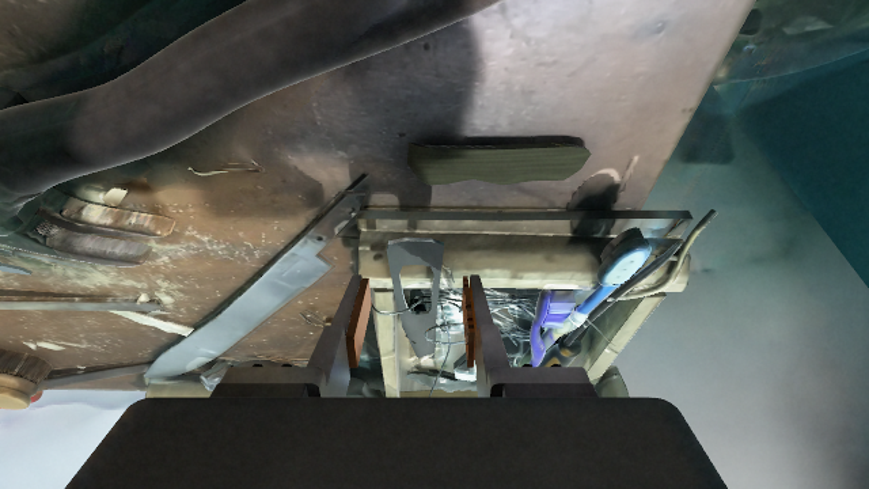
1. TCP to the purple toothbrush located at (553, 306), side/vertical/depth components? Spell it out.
right: seven centimetres, down: two centimetres, forward: two centimetres
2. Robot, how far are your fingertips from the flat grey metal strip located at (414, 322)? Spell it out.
seven centimetres
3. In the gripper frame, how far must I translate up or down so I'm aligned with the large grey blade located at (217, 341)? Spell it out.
down: eleven centimetres
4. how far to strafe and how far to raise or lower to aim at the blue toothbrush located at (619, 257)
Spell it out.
right: nine centimetres, up: one centimetre
